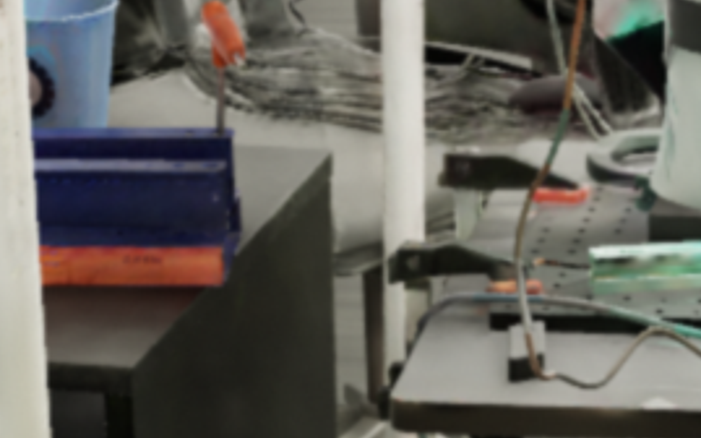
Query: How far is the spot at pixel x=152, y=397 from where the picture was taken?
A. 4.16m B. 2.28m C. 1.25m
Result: A. 4.16m
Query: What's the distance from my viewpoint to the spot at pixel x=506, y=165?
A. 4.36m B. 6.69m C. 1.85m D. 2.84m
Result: A. 4.36m
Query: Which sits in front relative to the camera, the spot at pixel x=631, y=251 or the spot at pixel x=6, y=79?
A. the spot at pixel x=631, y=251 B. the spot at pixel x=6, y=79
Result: B. the spot at pixel x=6, y=79
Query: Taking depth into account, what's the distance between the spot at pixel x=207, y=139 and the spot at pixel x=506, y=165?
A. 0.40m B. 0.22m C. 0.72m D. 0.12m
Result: B. 0.22m
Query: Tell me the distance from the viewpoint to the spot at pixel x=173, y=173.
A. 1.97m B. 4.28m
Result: B. 4.28m
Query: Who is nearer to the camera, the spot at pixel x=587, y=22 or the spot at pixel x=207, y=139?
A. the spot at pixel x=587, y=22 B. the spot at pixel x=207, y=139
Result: B. the spot at pixel x=207, y=139
